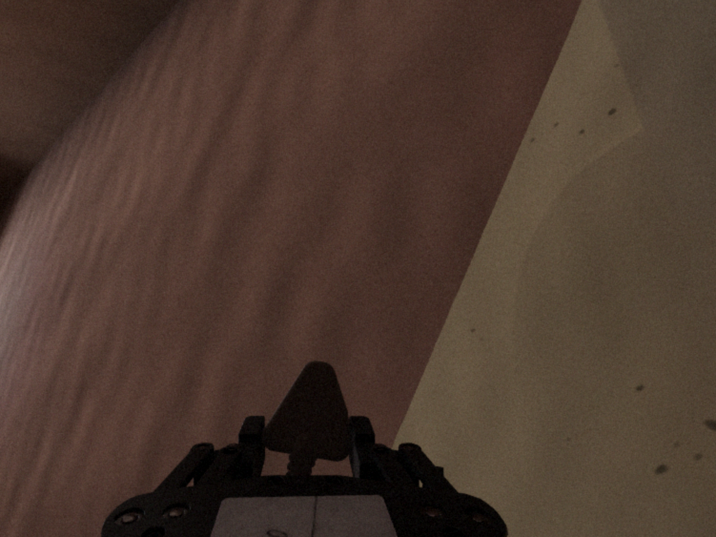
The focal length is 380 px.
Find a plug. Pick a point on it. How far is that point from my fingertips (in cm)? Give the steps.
Where the fingertips would meet: at (306, 440), depth ≈ 15.5 cm
Plug: at (311, 429), depth ≈ 14.9 cm
Ahead = object depth − fingertip depth = 14.9 − 15.5 = -0.6 cm
Right of the fingertips ≈ 0.2 cm
Down from the fingertips ≈ -0.7 cm
Total distance = √(ahead² + right² + down²) = √((-0.6)² + 0.2² + (-0.7)²) = 0.9 cm
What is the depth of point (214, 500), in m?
0.094
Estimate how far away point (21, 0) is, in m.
1.318
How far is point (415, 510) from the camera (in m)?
0.090
